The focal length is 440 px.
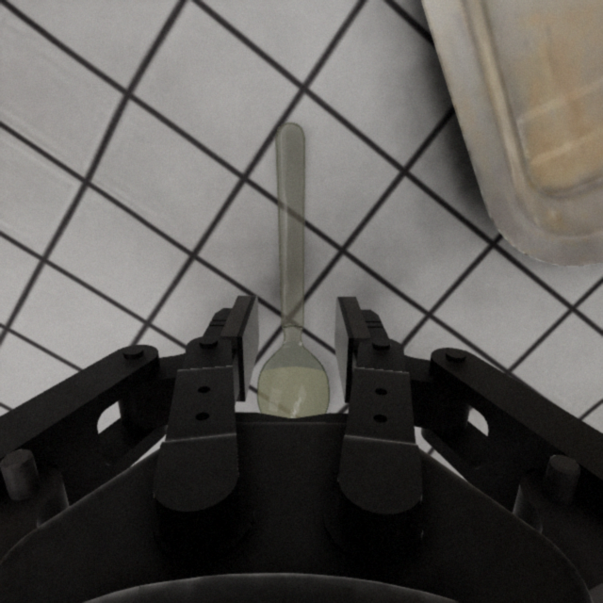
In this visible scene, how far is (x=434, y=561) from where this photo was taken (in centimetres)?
6.0

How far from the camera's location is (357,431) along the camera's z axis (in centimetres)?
7.7

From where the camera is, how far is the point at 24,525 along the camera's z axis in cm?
7.3

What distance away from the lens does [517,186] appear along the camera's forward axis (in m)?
0.150

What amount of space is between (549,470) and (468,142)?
104 mm

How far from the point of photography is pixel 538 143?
0.513 feet

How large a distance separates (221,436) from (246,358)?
2.45 inches

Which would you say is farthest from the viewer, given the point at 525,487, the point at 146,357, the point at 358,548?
the point at 146,357

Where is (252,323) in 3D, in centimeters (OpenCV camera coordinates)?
(-1.6, 0.7, 14.8)

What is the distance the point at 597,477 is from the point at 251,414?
64mm

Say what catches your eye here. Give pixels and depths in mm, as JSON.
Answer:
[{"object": "translucent spoon", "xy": [291, 392], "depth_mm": 197}]

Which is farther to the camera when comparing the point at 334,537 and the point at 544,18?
the point at 544,18

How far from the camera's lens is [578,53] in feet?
0.481

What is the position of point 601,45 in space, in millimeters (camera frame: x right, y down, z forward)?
(100, -85, 146)

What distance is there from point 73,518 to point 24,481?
18 millimetres

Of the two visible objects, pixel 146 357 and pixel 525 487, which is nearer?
pixel 525 487

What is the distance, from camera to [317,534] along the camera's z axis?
2.52 inches

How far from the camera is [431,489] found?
0.237 feet
